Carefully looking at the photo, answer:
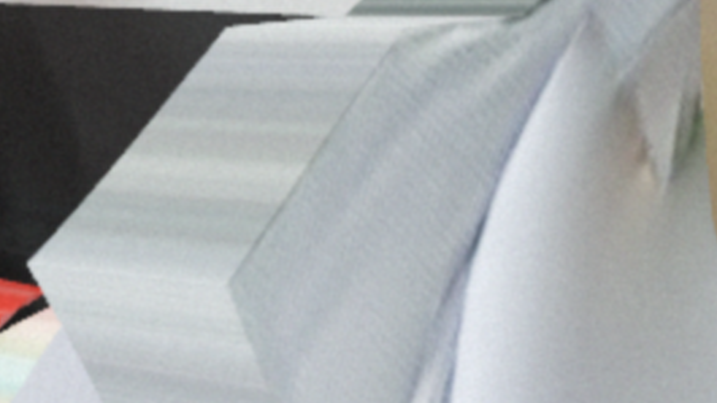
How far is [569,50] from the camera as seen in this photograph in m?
0.326

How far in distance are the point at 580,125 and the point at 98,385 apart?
0.153 metres

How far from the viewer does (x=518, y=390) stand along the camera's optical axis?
13.21 inches

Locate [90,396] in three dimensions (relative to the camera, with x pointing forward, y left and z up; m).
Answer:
(0.307, 0.062, -0.045)

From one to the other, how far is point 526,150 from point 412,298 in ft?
0.183

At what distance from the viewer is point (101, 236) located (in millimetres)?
232

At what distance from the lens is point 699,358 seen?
1.485 feet

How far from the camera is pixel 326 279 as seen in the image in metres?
0.253

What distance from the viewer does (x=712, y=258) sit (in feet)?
1.487

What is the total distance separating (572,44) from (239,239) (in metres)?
0.125

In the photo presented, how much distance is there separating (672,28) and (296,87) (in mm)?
149

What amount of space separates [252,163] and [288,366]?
0.122 feet

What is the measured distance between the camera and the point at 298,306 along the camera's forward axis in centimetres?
24.4

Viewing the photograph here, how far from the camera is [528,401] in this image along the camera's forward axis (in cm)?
34.1

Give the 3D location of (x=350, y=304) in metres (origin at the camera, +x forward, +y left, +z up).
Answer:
(0.262, 0.002, -0.020)

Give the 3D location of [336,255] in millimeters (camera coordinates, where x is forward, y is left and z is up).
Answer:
(257, 4, -10)

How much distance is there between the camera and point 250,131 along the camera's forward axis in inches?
9.97

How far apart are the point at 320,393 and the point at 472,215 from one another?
0.071 meters
